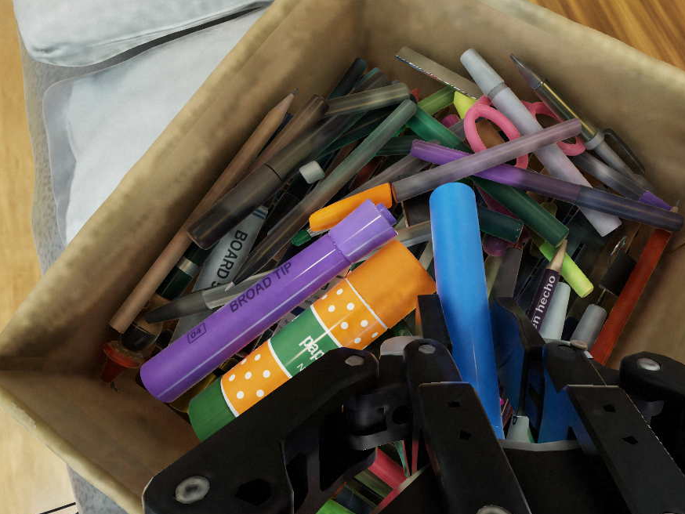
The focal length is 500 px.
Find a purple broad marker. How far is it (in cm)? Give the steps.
Position in the image: (280, 294)
Opposite edges: (148, 390), (337, 248)
Span in the image = sqrt((337 - 148)**2 + (390 - 248)**2) = 236 px
Real span ~ 9.2 cm
Distance = focal length * real span / span in the image = 500 * 9.2 / 236 = 19.5 cm
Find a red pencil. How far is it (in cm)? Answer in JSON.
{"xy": [650, 258], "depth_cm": 22.2}
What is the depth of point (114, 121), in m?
0.616
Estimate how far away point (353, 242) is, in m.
0.191
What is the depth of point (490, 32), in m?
0.230
